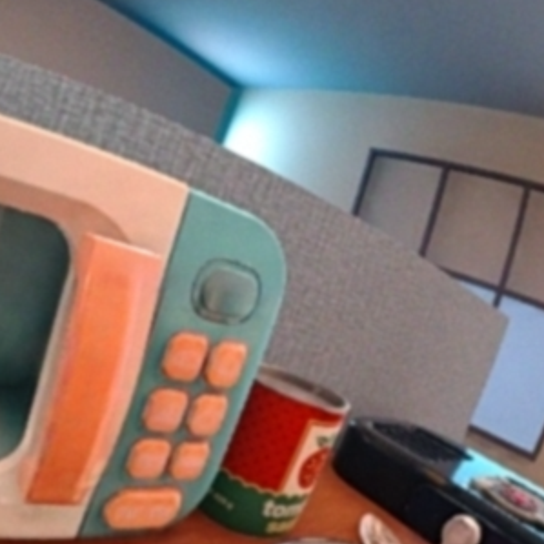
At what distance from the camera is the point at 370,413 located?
0.456 metres

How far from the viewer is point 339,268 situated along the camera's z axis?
1.248 ft

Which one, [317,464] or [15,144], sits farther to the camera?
[317,464]

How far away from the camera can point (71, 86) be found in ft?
0.749

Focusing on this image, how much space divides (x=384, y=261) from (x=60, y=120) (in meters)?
0.290

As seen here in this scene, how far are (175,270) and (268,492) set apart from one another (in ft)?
0.425

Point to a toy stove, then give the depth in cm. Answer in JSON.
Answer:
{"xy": [453, 499], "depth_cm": 28.7}

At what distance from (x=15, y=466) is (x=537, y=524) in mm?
319

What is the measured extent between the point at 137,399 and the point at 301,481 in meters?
0.109

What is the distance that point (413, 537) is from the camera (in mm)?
290

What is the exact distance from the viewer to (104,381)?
13.8cm

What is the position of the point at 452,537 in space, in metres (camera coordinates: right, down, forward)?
(0.124, 0.163, 0.259)

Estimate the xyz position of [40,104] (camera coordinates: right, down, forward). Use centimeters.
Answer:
(-11.8, -9.2, 22.0)

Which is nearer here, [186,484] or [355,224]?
[186,484]

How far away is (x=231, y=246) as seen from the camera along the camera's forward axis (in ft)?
0.593

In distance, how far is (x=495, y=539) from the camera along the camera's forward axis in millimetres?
250

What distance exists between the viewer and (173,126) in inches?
10.65
